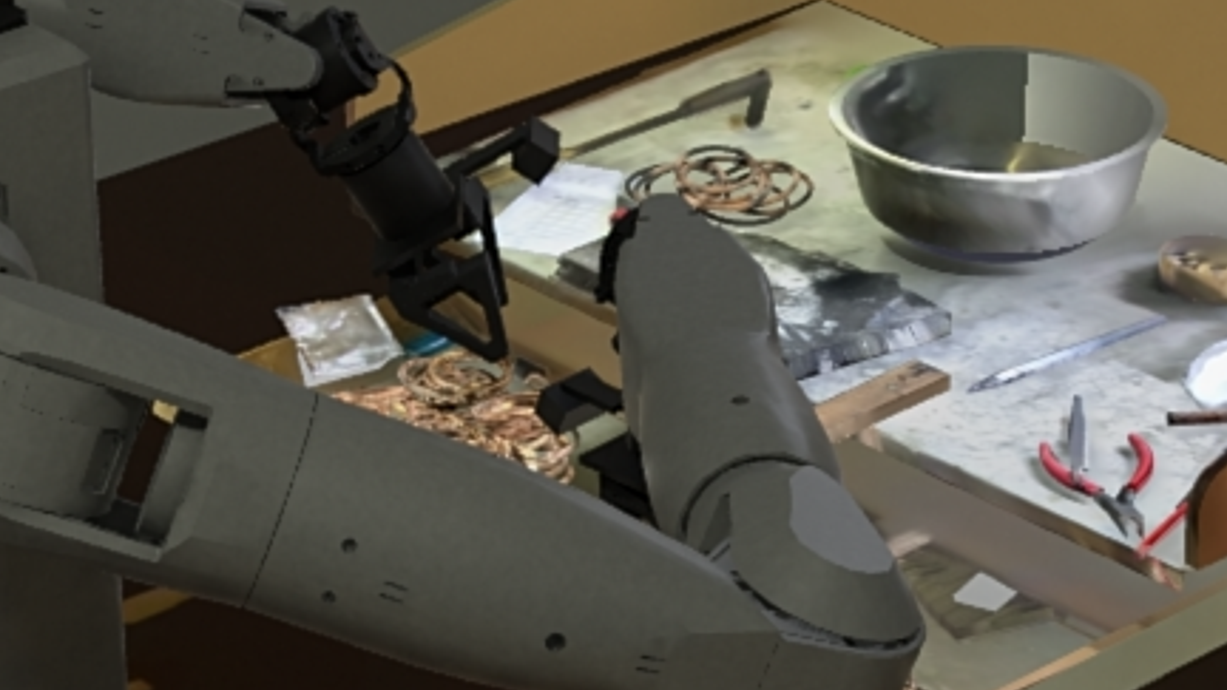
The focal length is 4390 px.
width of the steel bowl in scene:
21 centimetres.
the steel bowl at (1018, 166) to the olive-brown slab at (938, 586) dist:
46 centimetres.
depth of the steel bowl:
319 centimetres.
